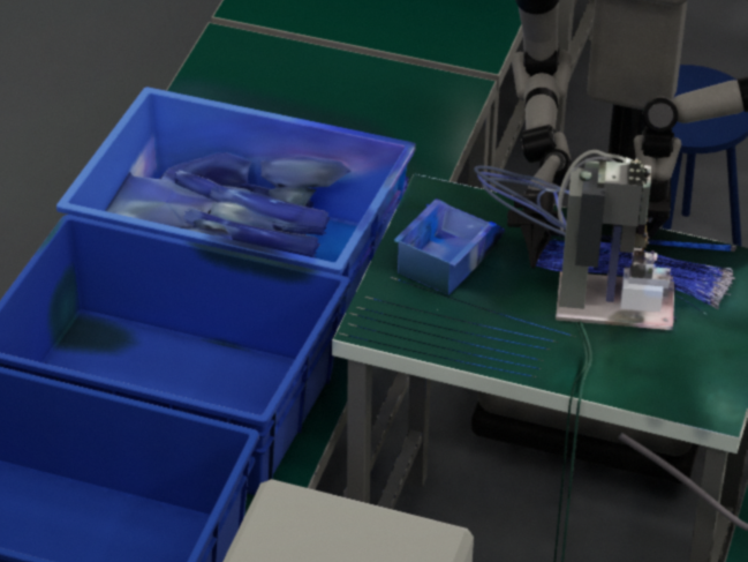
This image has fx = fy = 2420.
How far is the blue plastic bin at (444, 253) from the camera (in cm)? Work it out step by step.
True size ~ 16.2 cm
Edge pixels: (404, 229), (480, 263)
Size in pixels = sqrt((480 - 404)**2 + (263 - 229)**2) = 83 px
Distance from the camera = focal length * true size / size in pixels = 2420 * 16.2 / 83 = 472.3 cm
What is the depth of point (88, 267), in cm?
479.5
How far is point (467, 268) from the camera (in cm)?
452.0
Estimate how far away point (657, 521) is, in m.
5.179
